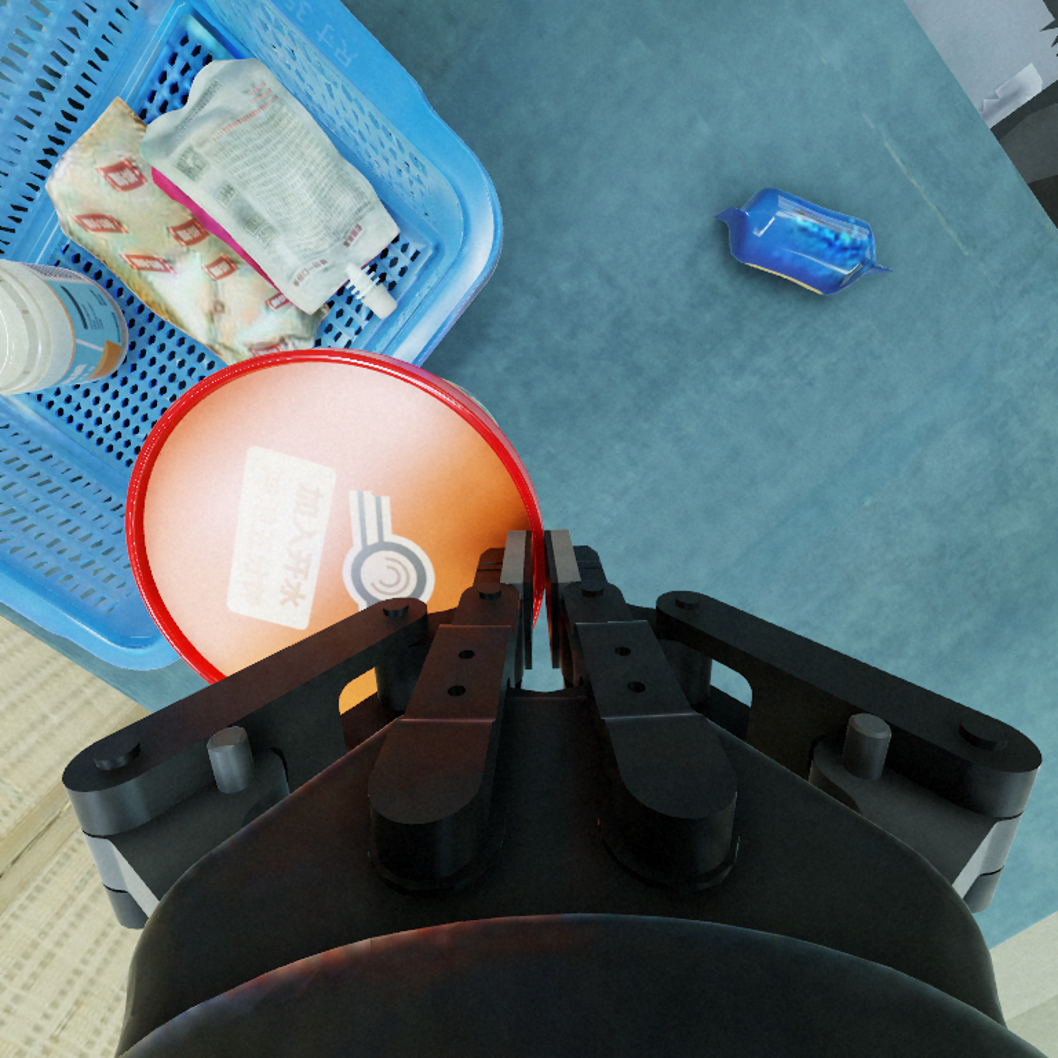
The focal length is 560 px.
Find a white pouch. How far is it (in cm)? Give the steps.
Location: (208, 146)
Opposite edges: (224, 242), (329, 137)
Span in the image = √((329 - 224)² + (242 - 137)²) = 148 px
Physical span ≈ 8.3 cm
Distance = focal length × physical span / span in the image = 560 × 8.3 / 148 = 31.4 cm
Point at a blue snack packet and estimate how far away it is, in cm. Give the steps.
Location: (805, 239)
Opposite edges: (721, 212), (882, 272)
Span in the image = √((882 - 721)² + (272 - 212)²) = 172 px
Physical span ≈ 10.4 cm
Distance = focal length × physical span / span in the image = 560 × 10.4 / 172 = 33.9 cm
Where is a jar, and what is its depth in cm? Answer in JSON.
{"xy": [104, 356], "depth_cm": 34.6}
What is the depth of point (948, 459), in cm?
40.5
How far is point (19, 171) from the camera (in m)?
0.316
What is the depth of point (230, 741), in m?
0.076
